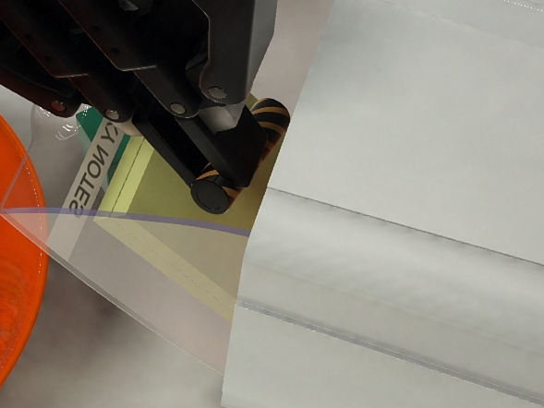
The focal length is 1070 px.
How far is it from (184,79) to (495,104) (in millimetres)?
92

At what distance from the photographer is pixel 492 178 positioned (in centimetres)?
30.6

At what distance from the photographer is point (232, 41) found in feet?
0.90

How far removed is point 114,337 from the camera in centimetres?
42.0

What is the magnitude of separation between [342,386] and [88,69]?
130 mm

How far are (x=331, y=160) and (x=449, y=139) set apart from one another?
36 millimetres

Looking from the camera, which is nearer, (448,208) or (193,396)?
(448,208)

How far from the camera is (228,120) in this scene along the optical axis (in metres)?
0.32

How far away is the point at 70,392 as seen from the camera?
1.339 feet

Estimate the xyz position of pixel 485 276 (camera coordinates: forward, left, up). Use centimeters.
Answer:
(29.3, -5.8, -2.0)

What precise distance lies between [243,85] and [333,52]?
0.146 ft

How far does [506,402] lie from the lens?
0.32 meters

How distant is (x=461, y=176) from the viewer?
12.04 inches

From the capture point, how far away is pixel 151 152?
14.73 inches

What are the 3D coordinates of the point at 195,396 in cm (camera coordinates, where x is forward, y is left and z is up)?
(41.2, 3.0, -7.4)

